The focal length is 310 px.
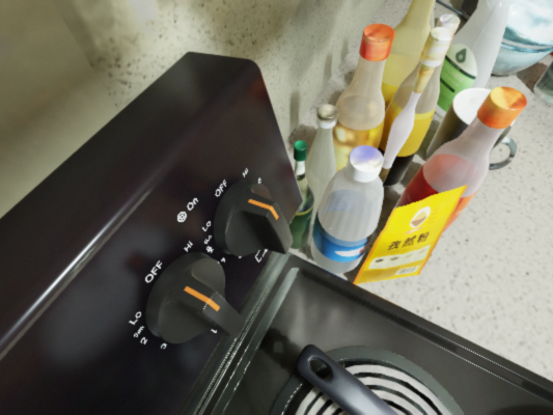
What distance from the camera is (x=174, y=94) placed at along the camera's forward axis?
18.6cm

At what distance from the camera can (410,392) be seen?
1.103 feet

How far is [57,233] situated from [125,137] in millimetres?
62

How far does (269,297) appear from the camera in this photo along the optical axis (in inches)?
15.57

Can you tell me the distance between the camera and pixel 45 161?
209 millimetres

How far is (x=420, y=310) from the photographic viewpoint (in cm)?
44.3

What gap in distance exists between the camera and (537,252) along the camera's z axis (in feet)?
1.580

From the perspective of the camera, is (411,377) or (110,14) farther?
(411,377)

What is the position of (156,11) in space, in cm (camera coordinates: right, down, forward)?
(-9.3, -15.0, 23.8)

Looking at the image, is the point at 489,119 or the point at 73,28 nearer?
the point at 73,28

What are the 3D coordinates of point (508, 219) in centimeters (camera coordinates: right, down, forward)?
(38.4, 2.0, 51.2)

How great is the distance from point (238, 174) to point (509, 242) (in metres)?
0.495

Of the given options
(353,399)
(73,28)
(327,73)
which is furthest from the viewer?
(327,73)

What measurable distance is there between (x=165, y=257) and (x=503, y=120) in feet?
1.016

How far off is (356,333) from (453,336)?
11.3cm

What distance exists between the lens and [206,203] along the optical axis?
18.7cm

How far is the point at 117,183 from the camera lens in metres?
0.150
